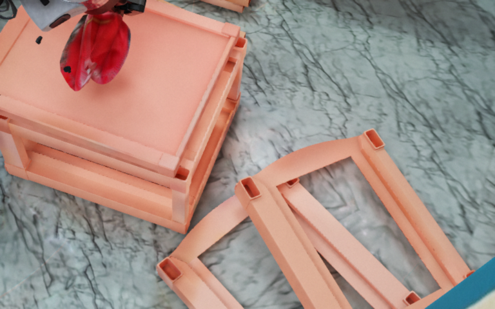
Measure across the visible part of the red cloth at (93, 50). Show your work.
Physical size ~ 8.8 cm
Edges: (69, 38), (123, 65)
Size in the image = sqrt((123 - 69)**2 + (65 - 38)**2) = 60 px
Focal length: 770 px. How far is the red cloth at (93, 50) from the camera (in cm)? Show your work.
Depth = focal length * physical size / size in the image = 770 * 8.8 / 60 = 112.9 cm
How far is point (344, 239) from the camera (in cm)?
130.9
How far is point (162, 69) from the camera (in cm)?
122.6
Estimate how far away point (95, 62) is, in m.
1.112
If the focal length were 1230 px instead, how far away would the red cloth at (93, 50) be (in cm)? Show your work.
Depth = focal length * physical size / size in the image = 1230 * 8.8 / 60 = 180.4 cm
